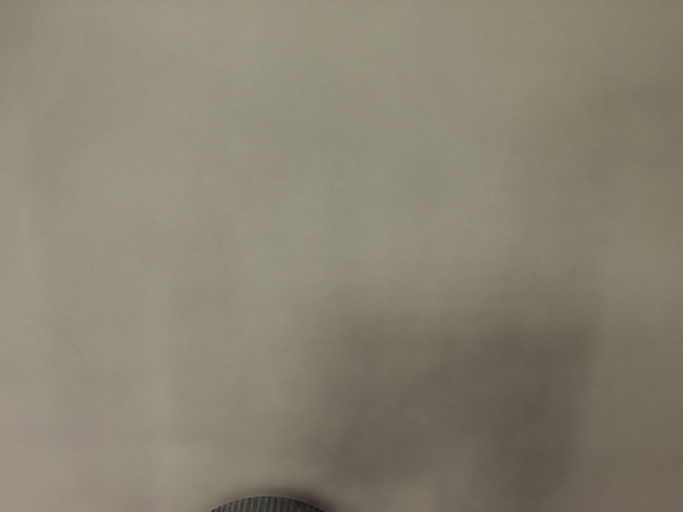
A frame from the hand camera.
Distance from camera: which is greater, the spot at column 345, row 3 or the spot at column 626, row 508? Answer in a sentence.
The spot at column 626, row 508 is more distant.

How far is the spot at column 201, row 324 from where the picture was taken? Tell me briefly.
Looks like 13.5 cm.

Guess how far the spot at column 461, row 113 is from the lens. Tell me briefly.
Maybe 12.4 cm.

